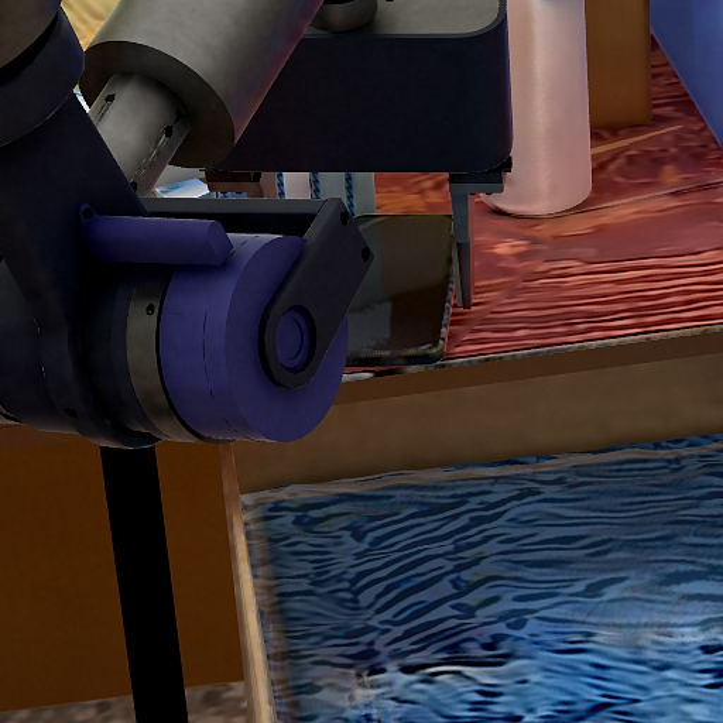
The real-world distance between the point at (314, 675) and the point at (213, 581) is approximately 2.4 feet.
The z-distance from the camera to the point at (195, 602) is 7.3 feet.
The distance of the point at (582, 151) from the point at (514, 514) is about 0.7 feet.
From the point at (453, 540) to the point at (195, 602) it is 2.2 feet.
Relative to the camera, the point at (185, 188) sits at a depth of 4.9 feet.
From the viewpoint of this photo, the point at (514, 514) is 5.3 feet away.
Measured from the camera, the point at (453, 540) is 5.3 feet away.
